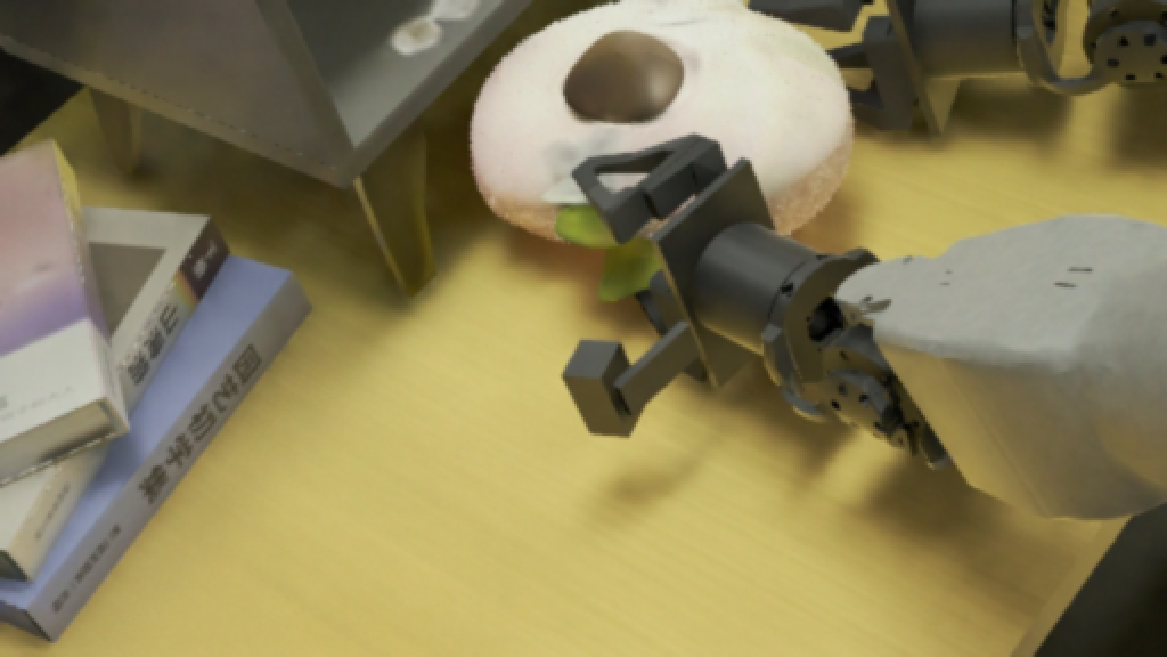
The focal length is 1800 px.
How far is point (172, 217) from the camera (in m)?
1.05
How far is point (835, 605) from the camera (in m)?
0.84
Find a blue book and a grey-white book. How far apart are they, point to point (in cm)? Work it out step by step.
Blue book: at (165, 441), depth ≈ 97.7 cm
Grey-white book: at (153, 258), depth ≈ 102.9 cm
Offset across the image ≈ 10.3 cm
Depth offset = 102.9 − 97.7 = 5.2 cm
Straight-line distance = √(offset across the image² + depth offset²) = √(10.3² + 5.2²) = 11.5 cm
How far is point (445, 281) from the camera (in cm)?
104.8
